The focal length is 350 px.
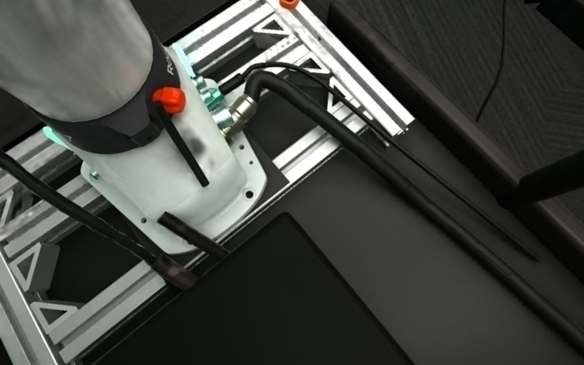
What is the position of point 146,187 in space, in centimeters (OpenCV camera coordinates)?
(-13.2, 0.4, 31.7)

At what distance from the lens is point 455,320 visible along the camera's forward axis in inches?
15.43

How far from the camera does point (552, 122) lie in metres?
1.33

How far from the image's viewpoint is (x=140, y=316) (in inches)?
15.71

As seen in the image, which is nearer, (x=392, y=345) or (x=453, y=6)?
(x=392, y=345)

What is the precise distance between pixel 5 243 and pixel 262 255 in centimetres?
30.6

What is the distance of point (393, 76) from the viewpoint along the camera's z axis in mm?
439

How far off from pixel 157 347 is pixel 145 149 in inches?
7.16

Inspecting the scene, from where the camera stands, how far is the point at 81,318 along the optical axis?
0.37 metres

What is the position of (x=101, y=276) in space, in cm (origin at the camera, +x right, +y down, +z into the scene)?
(-22.4, 11.1, 41.2)

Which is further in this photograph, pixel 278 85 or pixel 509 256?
pixel 509 256

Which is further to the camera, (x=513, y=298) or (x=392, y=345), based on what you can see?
(x=513, y=298)

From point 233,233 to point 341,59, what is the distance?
25.5cm

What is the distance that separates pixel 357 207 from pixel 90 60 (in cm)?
31.3

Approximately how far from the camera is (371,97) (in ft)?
1.45

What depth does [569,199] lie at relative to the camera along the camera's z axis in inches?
49.41

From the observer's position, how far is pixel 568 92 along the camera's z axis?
4.444 ft

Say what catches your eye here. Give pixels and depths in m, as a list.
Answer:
- thin black cord [260, 66]: 0.405 m
- thick black cord [541, 301]: 0.377 m
